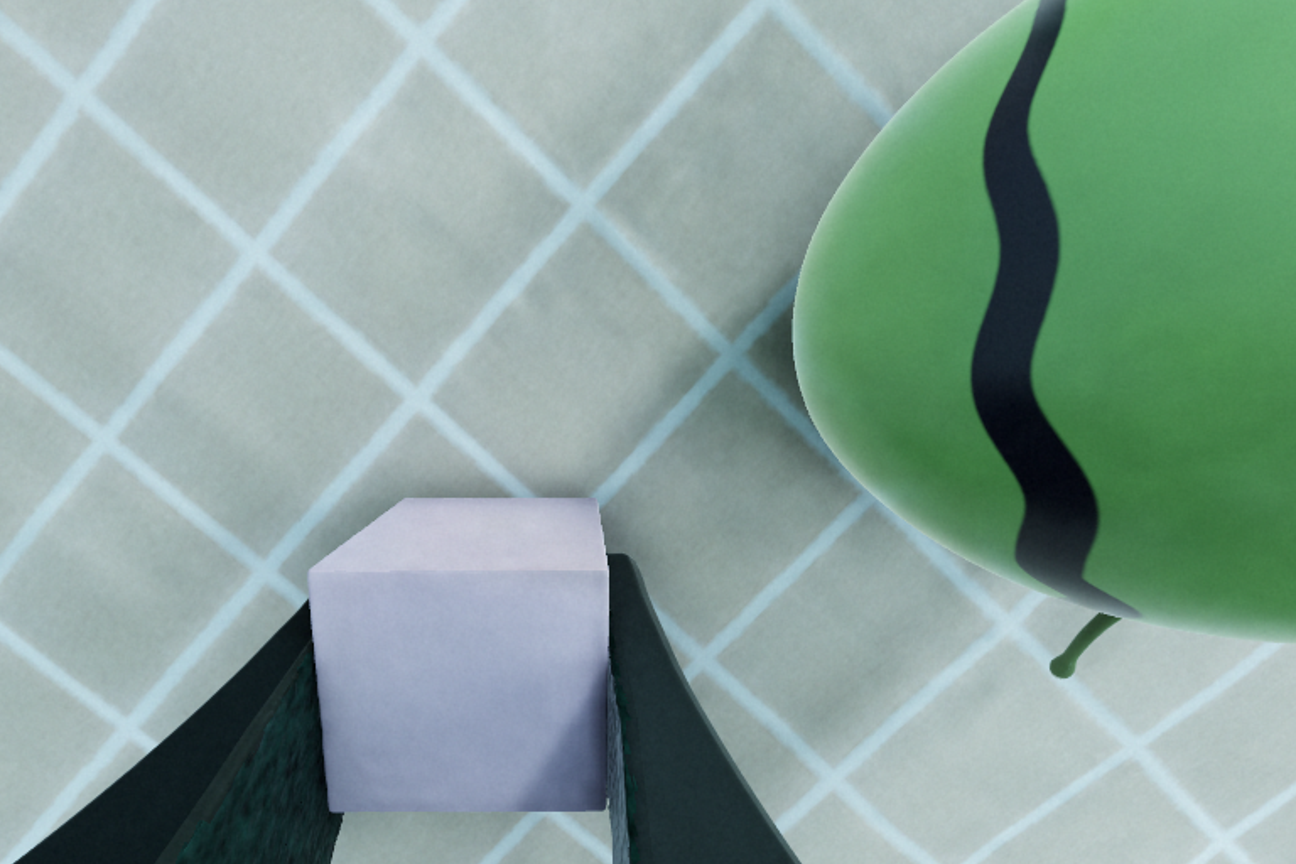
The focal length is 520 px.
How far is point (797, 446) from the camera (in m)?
0.102
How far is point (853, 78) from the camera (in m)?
0.093
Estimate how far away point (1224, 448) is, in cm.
3.7
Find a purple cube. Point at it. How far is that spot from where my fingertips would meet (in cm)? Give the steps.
Where the fingertips would meet: pixel (491, 590), depth ~ 9.4 cm
Purple cube: pixel (480, 621), depth ~ 6.7 cm
Forward = object depth - fingertip depth = 6.7 - 9.4 = -2.7 cm
Right of the fingertips ~ 0.3 cm
Down from the fingertips ~ -0.2 cm
Straight-line distance = sqrt(forward**2 + right**2 + down**2) = sqrt((-2.7)**2 + 0.3**2 + (-0.2)**2) = 2.7 cm
